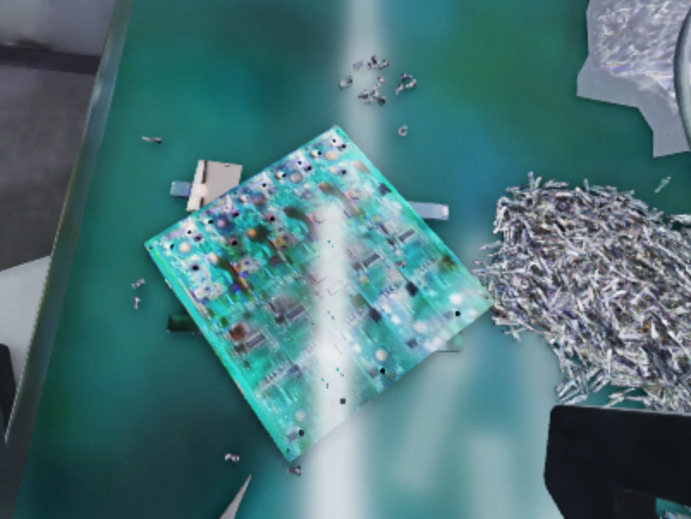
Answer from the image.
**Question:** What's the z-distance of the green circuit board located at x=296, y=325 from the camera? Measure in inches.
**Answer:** 9.9 inches.

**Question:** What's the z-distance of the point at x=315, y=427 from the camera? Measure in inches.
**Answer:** 9.1 inches.

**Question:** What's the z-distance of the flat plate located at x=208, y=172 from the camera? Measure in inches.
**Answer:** 10.9 inches.

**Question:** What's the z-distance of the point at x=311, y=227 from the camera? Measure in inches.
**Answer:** 10.8 inches.

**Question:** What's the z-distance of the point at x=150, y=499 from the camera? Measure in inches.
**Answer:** 8.3 inches.

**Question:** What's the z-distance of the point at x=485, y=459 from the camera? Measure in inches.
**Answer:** 9.8 inches.

